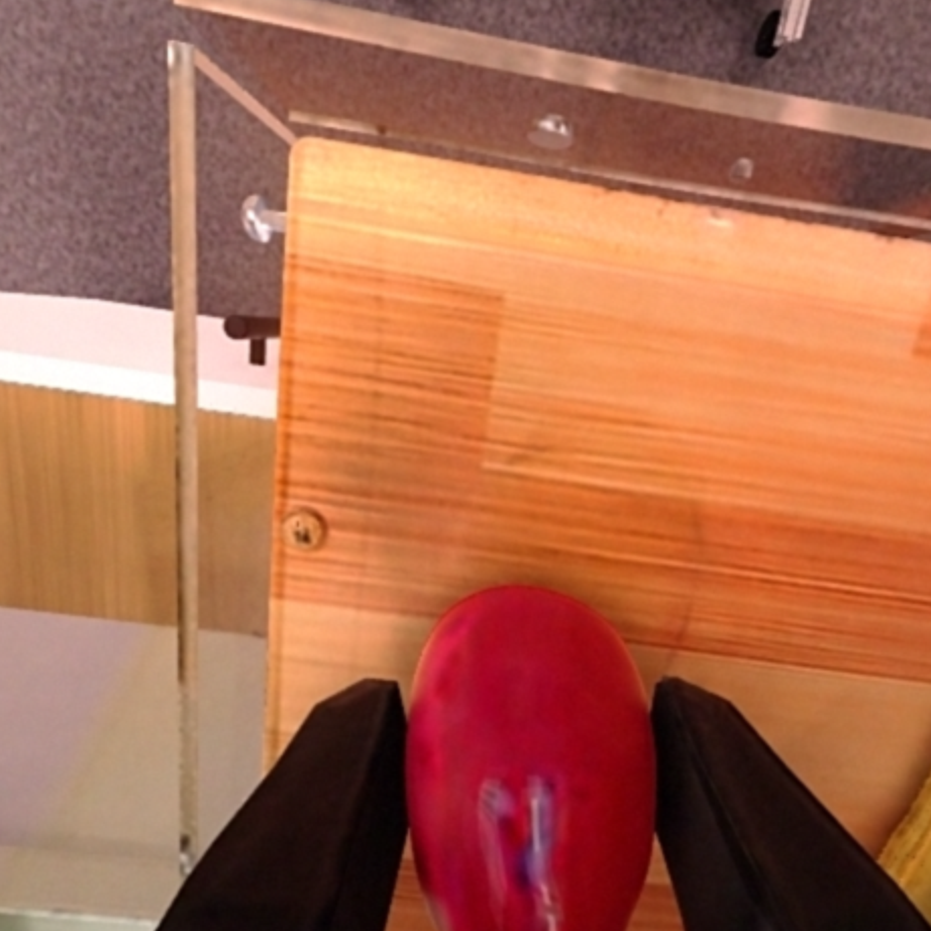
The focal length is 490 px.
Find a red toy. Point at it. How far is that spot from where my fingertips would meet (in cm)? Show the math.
Where the fingertips would meet: pixel (528, 735), depth: about 8.2 cm
Red toy: pixel (550, 885), depth: about 5.4 cm
Ahead = object depth - fingertip depth = 5.4 - 8.2 = -2.8 cm
Right of the fingertips: about 0.1 cm
Down from the fingertips: about 0.1 cm
Total distance = sqrt(ahead^2 + right^2 + down^2) = sqrt((-2.8)^2 + 0.1^2 + 0.1^2) = 2.8 cm
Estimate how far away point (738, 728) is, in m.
0.07
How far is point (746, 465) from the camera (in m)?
0.09
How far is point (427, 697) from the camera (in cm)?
7.2
